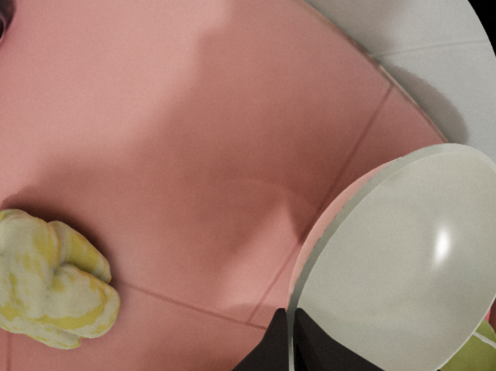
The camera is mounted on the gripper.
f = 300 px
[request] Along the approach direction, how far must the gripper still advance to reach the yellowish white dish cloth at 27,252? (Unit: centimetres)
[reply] 0.8 centimetres
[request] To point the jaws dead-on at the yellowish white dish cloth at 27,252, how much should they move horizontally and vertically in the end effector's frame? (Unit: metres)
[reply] left 0.130 metres, up 0.024 metres
